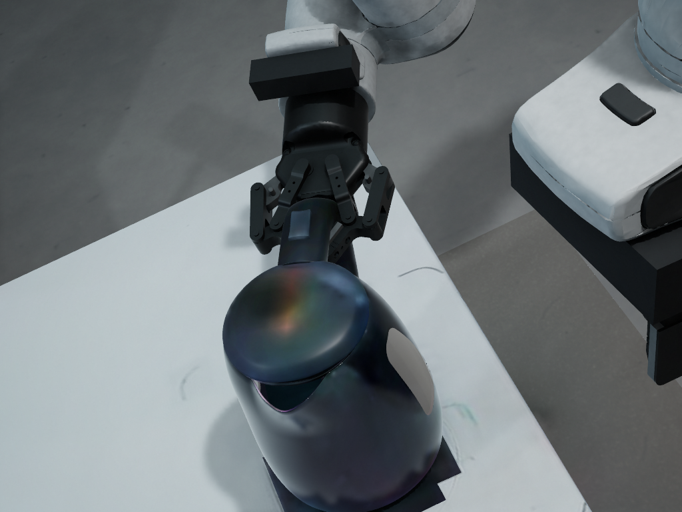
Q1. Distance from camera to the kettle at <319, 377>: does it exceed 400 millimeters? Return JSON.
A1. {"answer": true}

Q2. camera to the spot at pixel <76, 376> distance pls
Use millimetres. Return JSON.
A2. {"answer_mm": 1244}

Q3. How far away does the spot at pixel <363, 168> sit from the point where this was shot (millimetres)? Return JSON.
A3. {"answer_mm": 1031}

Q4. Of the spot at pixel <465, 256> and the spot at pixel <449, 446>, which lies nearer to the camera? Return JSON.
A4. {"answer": "spot at pixel <449, 446>"}

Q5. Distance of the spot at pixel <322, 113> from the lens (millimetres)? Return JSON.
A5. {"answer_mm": 1035}

